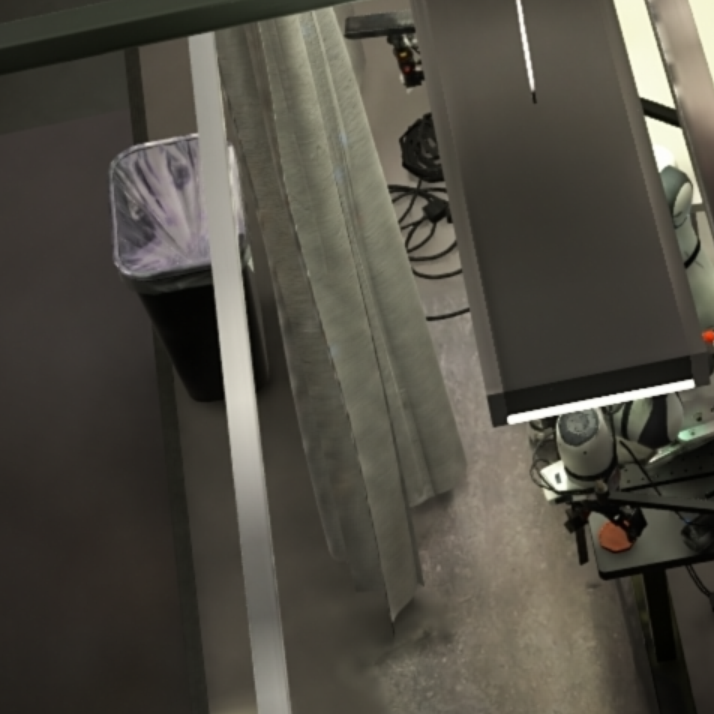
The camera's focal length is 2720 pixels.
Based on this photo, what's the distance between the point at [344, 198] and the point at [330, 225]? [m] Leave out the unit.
0.28

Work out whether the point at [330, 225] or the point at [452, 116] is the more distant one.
point at [330, 225]

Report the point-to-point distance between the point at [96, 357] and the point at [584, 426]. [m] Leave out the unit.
2.17

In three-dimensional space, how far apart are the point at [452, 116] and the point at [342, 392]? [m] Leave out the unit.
2.13

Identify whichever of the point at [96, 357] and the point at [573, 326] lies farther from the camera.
point at [96, 357]

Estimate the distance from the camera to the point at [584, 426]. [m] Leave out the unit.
4.34

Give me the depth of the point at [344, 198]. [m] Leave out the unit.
5.08

